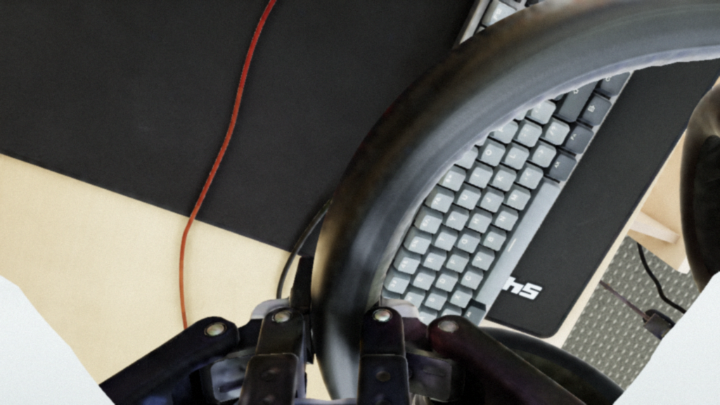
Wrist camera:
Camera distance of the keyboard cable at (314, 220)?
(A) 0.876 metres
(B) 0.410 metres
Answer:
(B) 0.410 metres
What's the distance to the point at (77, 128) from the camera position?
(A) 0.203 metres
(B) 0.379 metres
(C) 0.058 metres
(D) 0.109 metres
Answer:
(B) 0.379 metres
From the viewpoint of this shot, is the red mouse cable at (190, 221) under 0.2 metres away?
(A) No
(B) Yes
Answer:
(A) No
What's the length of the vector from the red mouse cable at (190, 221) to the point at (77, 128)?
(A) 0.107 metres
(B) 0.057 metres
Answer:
(A) 0.107 metres
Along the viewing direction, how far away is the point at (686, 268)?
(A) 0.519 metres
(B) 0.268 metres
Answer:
(A) 0.519 metres
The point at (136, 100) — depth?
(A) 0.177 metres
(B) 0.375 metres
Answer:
(B) 0.375 metres
